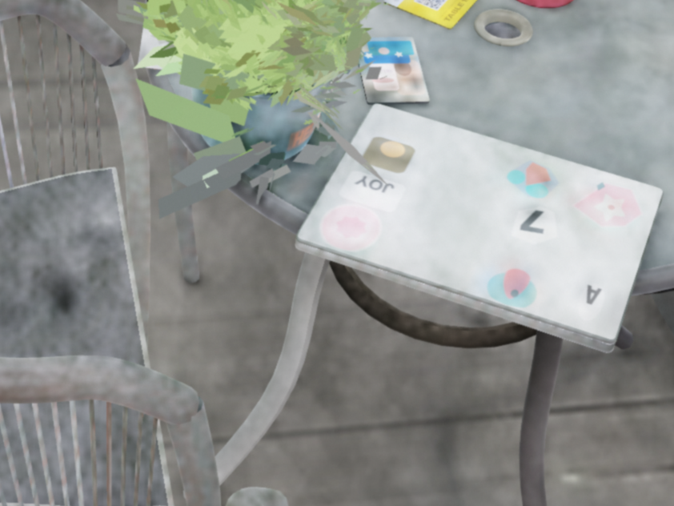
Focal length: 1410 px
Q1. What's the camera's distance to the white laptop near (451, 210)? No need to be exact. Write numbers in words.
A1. One hundred thirty-nine centimetres.

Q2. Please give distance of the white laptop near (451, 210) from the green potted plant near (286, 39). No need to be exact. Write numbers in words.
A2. Twenty-five centimetres.

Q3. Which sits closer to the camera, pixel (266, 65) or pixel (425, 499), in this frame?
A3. Pixel (266, 65).

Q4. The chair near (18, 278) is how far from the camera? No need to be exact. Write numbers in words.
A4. One hundred seventy-three centimetres.

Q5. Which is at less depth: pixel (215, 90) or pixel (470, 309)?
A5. Pixel (215, 90).

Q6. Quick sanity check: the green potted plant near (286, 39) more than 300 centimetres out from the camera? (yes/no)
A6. No.

